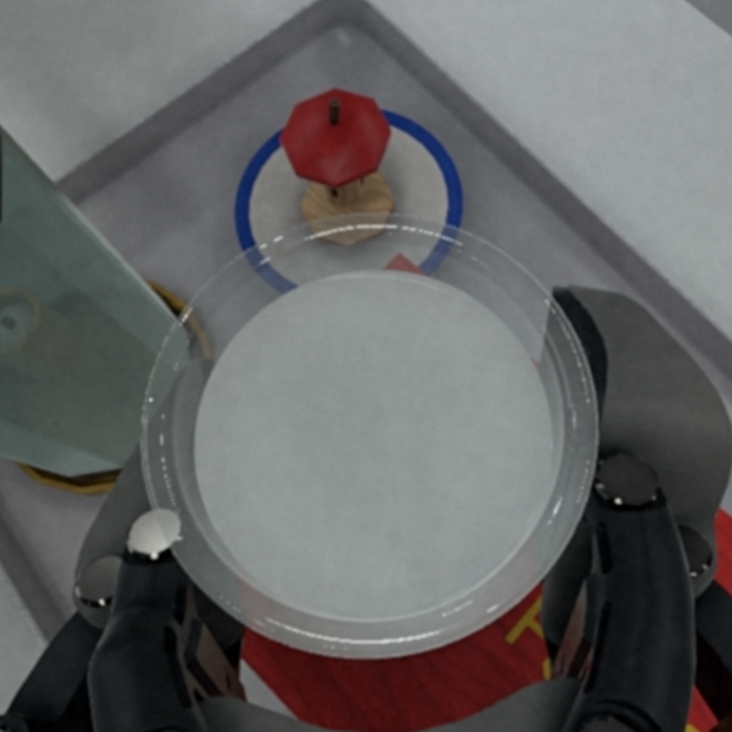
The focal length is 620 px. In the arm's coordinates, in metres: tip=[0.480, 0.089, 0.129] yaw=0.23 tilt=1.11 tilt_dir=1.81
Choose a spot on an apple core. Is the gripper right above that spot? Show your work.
Apple core: pixel (326, 145)
Spot straight below the gripper: (387, 405)
Gap right in the image ≈ -0.015 m
Gap up in the image ≈ 0.098 m
Image right, in the arm's axes = (cos(yaw), sin(yaw)) = (cos(0.23), sin(0.23)) = (0.974, 0.228)
Image up, in the arm's axes = (-sin(yaw), cos(yaw)) = (-0.228, 0.974)
Move = gap right · image right + gap up · image up = -0.015 · (0.974, 0.228) + 0.098 · (-0.228, 0.974) = (-0.037, 0.092) m
New position = tip + move = (0.480, 0.089) + (-0.037, 0.092) = (0.443, 0.181) m
Distance to move = √((-0.037)² + 0.092²) = 0.099 m
Lined up (within 0.02 m)? 0.099 ≥ 0.02, so no
